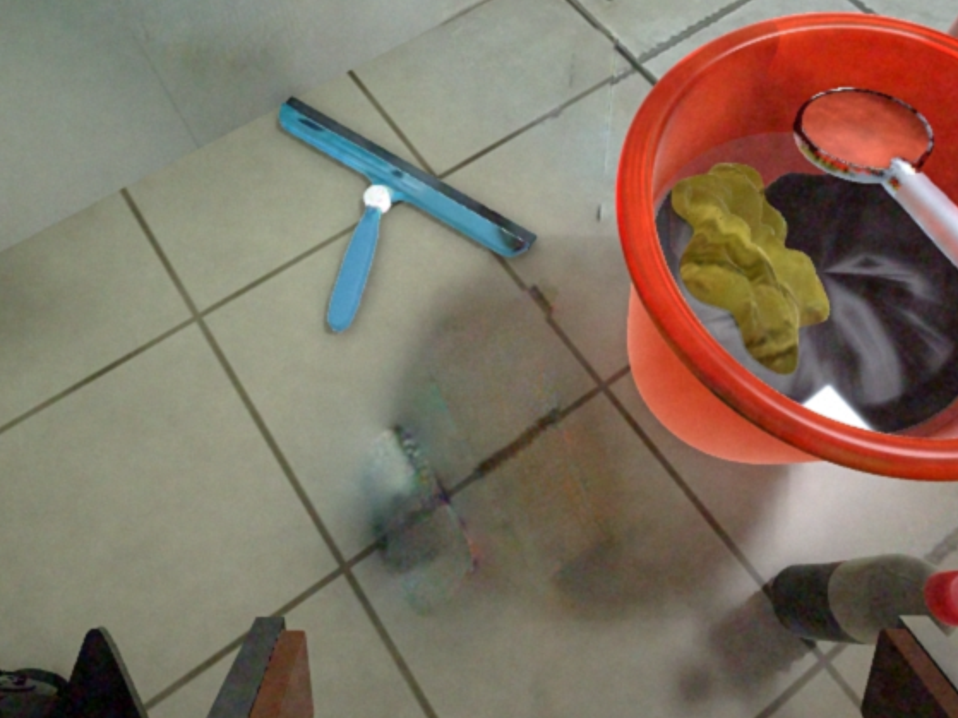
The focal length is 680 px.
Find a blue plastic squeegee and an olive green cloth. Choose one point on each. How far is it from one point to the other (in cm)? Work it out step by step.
Blue plastic squeegee: pixel (389, 179), depth ≈ 75.7 cm
Olive green cloth: pixel (773, 283), depth ≈ 47.6 cm
Offset across the image ≈ 33.4 cm
Depth offset = 75.7 - 47.6 = 28.1 cm
Distance = √(offset across the image² + depth offset²) = √(33.4² + 28.1²) = 43.6 cm
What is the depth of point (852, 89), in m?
0.521
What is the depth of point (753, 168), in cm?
53.5
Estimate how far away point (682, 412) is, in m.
0.540
